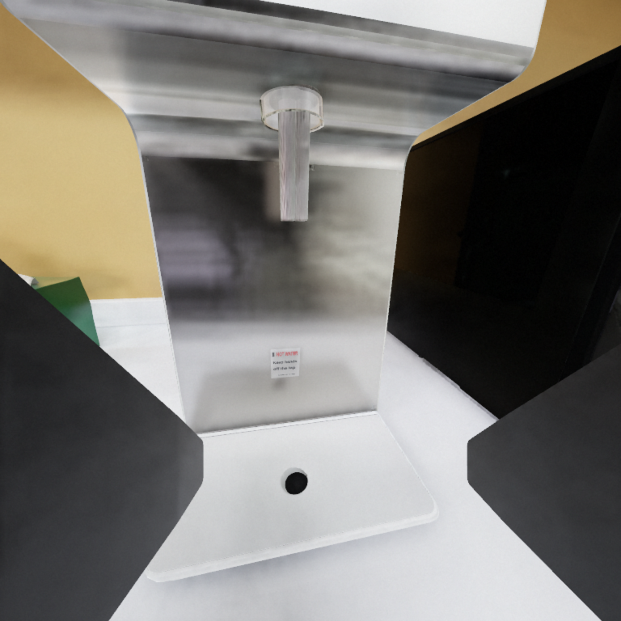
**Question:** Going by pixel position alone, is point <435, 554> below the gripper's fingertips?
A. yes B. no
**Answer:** A. yes

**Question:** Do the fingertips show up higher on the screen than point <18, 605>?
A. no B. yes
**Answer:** B. yes

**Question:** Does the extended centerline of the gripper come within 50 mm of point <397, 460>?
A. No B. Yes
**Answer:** A. No

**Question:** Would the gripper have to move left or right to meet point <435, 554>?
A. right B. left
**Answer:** A. right

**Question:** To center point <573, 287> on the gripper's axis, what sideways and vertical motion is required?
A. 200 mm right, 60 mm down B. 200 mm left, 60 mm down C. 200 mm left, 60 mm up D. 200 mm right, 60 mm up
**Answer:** D. 200 mm right, 60 mm up

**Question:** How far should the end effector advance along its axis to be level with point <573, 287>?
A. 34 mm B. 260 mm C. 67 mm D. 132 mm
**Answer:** D. 132 mm

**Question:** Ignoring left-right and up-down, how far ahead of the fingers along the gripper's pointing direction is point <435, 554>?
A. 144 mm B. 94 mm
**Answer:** B. 94 mm

